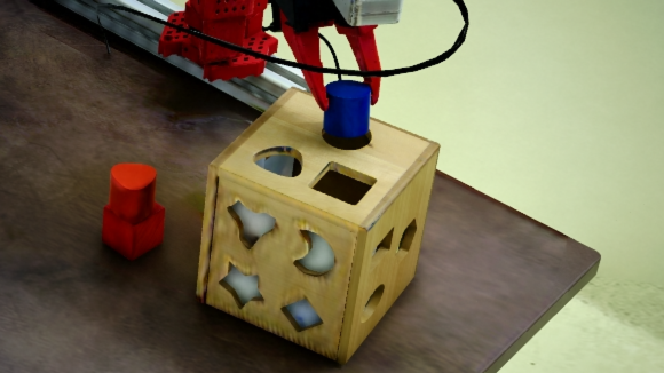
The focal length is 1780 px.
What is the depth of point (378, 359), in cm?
142.9
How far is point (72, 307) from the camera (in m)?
1.430
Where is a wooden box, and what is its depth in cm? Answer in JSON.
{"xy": [286, 137], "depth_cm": 141.3}
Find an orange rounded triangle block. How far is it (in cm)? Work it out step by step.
Location: (132, 192)
Edge pixels: (130, 222), (134, 163)
Size in pixels = √((134 − 130)² + (222 − 163)²) = 59 px
Actual size ≈ 4.9 cm
Distance = focal length × actual size ÷ size in pixels = 1780 × 4.9 ÷ 59 = 147.8 cm
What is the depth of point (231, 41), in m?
1.608
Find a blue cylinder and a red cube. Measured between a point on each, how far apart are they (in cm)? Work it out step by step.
Blue cylinder: pixel (341, 114), depth ≈ 139.3 cm
Red cube: pixel (144, 240), depth ≈ 148.5 cm
Difference in the image plane ≈ 19.4 cm
Depth difference = 148.5 − 139.3 = 9.2 cm
Total distance = √(difference in the image plane² + depth difference²) = √(19.4² + 9.2²) = 21.5 cm
